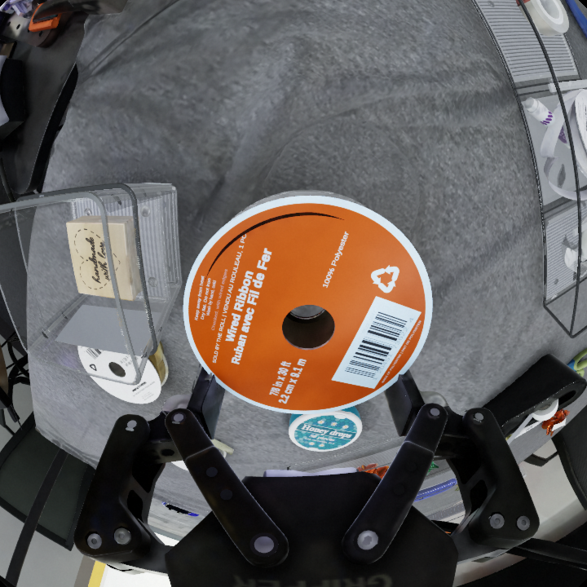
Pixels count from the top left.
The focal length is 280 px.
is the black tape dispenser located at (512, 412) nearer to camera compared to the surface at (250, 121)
No.
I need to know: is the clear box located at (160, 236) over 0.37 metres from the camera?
No.
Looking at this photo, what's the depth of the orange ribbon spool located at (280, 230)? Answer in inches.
About 3.7 inches.
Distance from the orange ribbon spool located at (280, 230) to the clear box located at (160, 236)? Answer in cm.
approx 9.4 centimetres
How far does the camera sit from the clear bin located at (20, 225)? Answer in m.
Its depth is about 0.111 metres.
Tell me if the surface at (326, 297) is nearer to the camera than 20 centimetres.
Yes.
